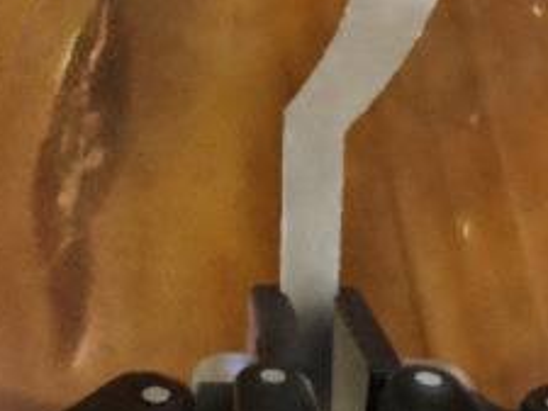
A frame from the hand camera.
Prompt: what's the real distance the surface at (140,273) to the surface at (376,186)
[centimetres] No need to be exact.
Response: 7cm

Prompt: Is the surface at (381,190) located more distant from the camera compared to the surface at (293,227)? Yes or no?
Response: Yes

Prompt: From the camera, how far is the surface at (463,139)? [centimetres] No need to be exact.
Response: 23cm

